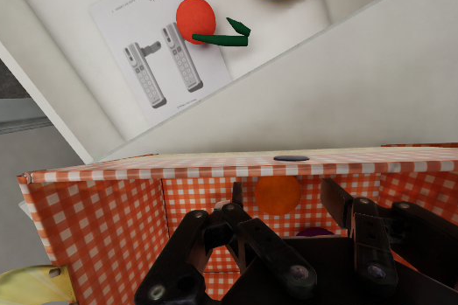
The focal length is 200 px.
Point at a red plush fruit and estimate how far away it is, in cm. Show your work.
Pixel: (203, 22)
Edge pixels: (177, 9), (237, 46)
Apparent span = √((237 - 177)² + (46 - 9)²) = 70 px
True span ≈ 8.7 cm
Distance from the camera = focal length × true span / apparent span = 200 × 8.7 / 70 = 24.9 cm
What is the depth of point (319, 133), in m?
0.180
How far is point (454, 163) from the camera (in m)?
0.083
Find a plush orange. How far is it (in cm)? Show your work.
Pixel: (277, 200)
Edge pixels: (255, 195), (301, 195)
Apparent span = 301 - 255 = 46 px
True span ≈ 3.9 cm
Distance from the camera = focal length × true span / apparent span = 200 × 3.9 / 46 = 17.0 cm
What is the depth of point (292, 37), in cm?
29.6
